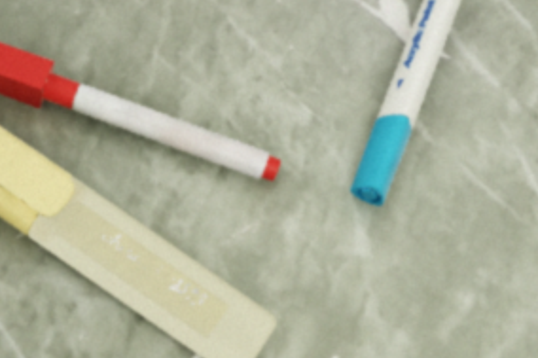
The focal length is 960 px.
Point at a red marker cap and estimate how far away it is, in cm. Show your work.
Position in the image: (10, 67)
Opposite edges: (18, 100), (34, 55)
Span in the image = √((34 − 18)² + (100 − 55)²) = 48 px
True span ≈ 1.6 cm
Distance from the camera = focal length × true span / span in the image = 960 × 1.6 / 48 = 32.0 cm
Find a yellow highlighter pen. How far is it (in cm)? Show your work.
Position in the image: (184, 315)
Opposite edges: (59, 212), (259, 350)
Span in the image = √((259 − 59)² + (350 − 212)²) = 243 px
True span ≈ 7.4 cm
Distance from the camera = focal length × true span / span in the image = 960 × 7.4 / 243 = 29.2 cm
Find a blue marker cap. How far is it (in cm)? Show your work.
Position in the image: (381, 156)
Opposite edges: (364, 200), (398, 114)
Span in the image = √((398 − 364)² + (200 − 114)²) = 92 px
True span ≈ 3.2 cm
Distance from the camera = focal length × true span / span in the image = 960 × 3.2 / 92 = 33.4 cm
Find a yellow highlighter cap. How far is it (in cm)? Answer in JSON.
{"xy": [8, 161], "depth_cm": 29.4}
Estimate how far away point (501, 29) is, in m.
0.361
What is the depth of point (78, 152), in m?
0.319
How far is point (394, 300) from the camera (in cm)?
31.8
